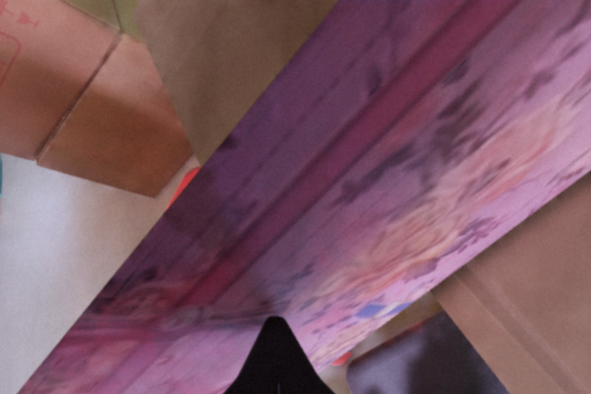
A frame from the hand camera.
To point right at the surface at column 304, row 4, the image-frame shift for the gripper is up.
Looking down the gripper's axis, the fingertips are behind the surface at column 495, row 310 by two inches.
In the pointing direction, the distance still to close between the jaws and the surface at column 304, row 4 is nine inches.
